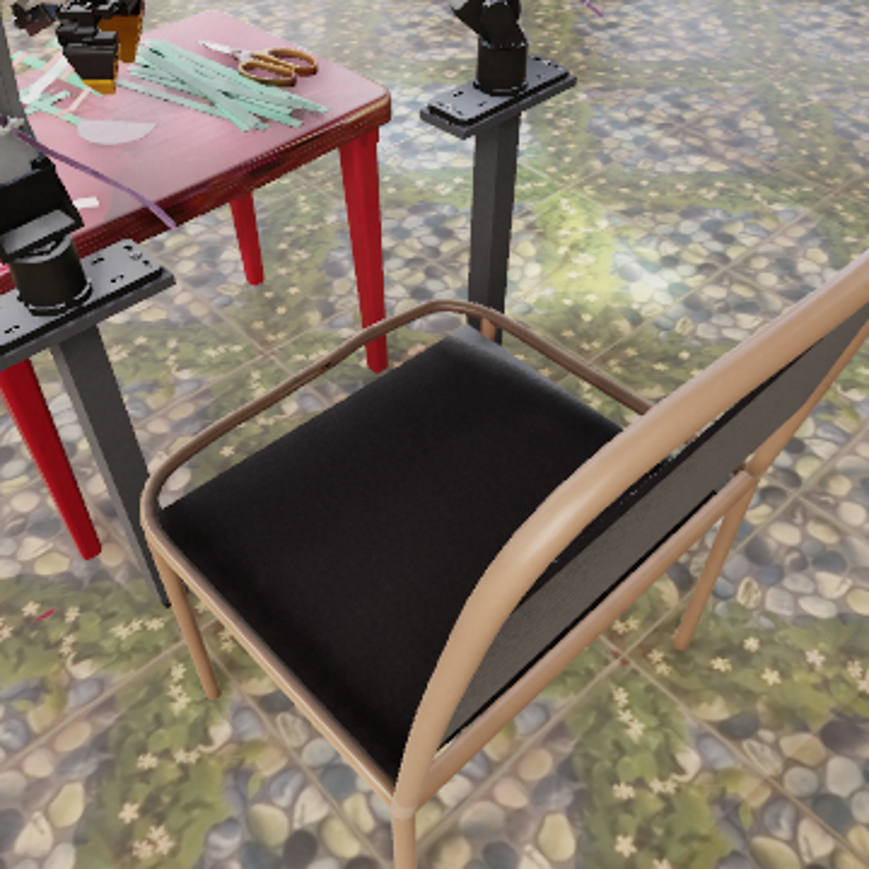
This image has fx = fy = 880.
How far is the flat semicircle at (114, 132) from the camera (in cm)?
112.4
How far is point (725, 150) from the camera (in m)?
2.00
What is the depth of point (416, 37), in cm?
246.9
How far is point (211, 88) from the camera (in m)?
1.16
